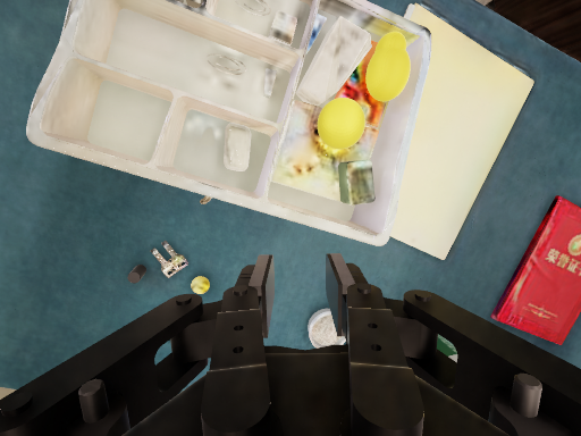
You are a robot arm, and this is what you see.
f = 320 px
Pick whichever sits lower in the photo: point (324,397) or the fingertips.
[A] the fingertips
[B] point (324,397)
B
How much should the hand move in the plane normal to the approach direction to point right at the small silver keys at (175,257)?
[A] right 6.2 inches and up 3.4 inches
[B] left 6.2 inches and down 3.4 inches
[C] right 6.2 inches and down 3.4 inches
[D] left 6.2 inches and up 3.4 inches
B
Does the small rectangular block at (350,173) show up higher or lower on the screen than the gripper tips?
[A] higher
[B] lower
A
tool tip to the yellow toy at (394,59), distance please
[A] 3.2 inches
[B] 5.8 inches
B
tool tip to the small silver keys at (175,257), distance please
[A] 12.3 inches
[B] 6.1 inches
A
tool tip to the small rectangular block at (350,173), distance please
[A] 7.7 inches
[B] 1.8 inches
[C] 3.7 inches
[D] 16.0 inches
C
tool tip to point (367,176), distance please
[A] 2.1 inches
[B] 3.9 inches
B
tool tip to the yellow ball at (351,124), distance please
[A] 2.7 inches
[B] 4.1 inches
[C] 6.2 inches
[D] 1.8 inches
B
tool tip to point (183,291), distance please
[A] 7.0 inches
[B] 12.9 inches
B
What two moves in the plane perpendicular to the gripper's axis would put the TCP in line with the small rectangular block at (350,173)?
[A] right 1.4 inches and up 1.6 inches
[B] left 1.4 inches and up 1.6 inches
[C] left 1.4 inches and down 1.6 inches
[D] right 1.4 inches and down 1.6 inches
A
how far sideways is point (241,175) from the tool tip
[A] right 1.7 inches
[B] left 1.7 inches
B
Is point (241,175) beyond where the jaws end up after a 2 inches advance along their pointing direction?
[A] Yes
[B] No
A
